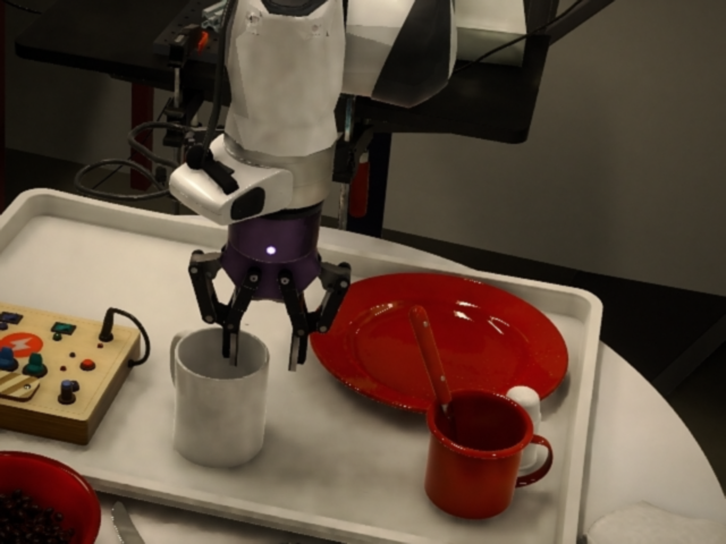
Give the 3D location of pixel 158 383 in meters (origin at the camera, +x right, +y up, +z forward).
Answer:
(-0.193, -0.105, 1.347)

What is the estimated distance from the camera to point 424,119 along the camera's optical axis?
5.181 feet

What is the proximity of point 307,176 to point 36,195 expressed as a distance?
57.5 cm

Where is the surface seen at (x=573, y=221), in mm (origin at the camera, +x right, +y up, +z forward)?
(444, 106, 3015)

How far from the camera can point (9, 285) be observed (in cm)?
146.4

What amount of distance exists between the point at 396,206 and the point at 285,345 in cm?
170.3

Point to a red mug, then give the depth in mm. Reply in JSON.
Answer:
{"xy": [491, 458], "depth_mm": 1176}

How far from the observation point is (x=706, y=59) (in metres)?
2.77

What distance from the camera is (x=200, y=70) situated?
1620mm

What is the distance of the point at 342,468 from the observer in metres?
1.27

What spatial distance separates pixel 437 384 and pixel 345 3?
1.092 feet

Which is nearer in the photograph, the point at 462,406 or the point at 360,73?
the point at 360,73

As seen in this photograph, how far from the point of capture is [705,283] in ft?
9.87

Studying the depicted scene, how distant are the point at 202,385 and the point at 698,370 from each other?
176.8 centimetres

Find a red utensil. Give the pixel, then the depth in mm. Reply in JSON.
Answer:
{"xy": [442, 396], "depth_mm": 1225}

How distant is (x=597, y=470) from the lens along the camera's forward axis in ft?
4.30

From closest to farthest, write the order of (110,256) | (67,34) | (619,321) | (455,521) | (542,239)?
1. (455,521)
2. (110,256)
3. (67,34)
4. (619,321)
5. (542,239)

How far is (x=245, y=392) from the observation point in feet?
3.99

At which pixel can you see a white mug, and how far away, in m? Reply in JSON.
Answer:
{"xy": [221, 390], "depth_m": 1.206}

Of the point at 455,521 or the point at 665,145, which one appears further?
the point at 665,145
